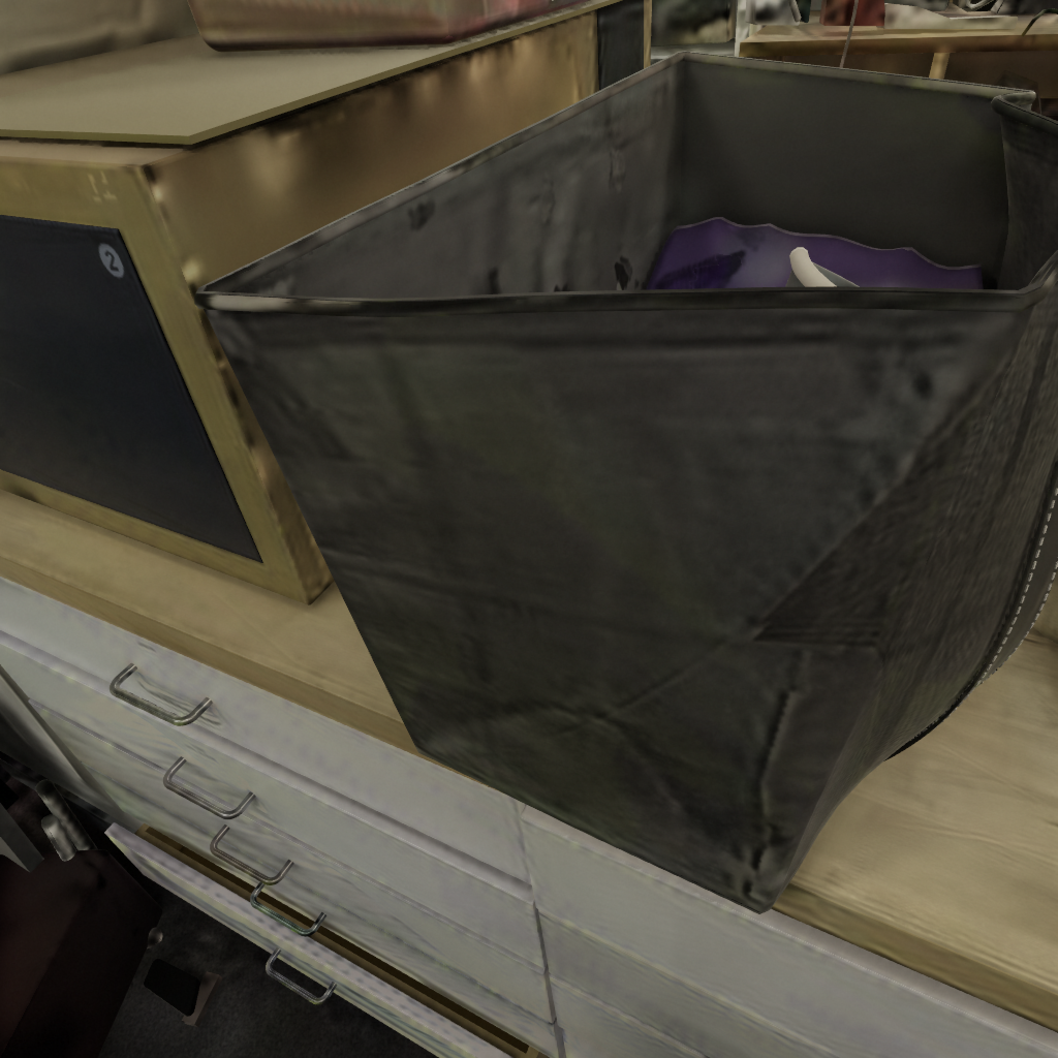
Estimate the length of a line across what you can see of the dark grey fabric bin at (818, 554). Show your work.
Physical span ≈ 39.6 cm
Edge pixels: (573, 104), (893, 756)
Apparent span = √((893 − 573)² + (756 − 104)²) = 726 px
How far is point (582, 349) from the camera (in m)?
0.243
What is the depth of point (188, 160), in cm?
38.5
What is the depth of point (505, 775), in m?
0.423
